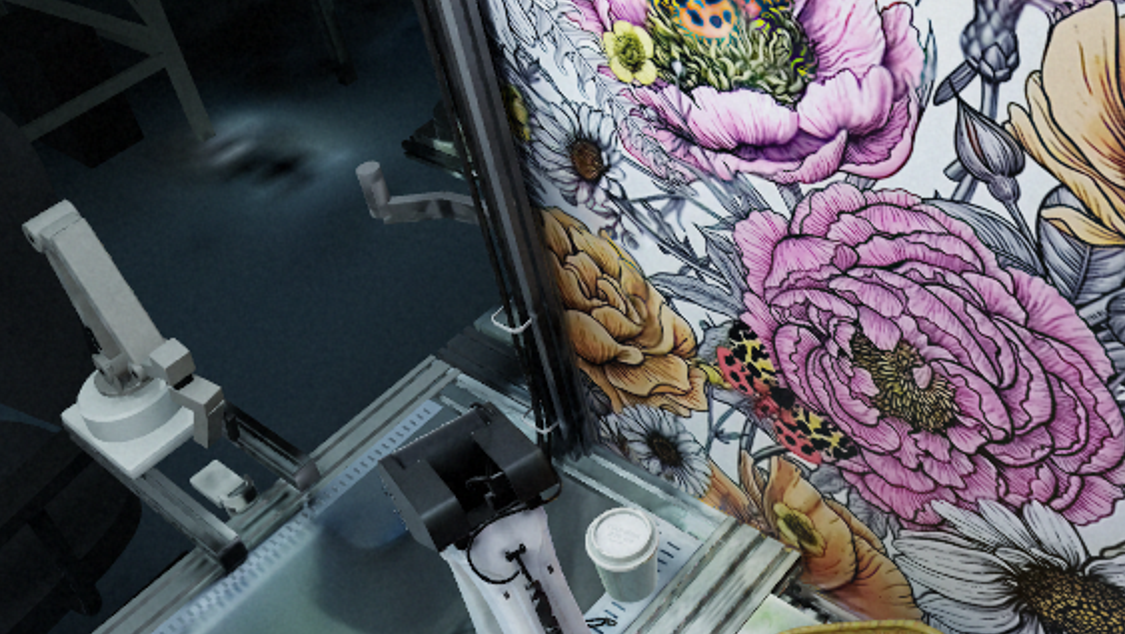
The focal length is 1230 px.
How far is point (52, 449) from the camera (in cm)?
171.3
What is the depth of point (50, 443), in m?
1.72
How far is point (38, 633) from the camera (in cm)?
178.3
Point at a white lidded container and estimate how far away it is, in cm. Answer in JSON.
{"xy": [632, 585], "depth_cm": 118.9}
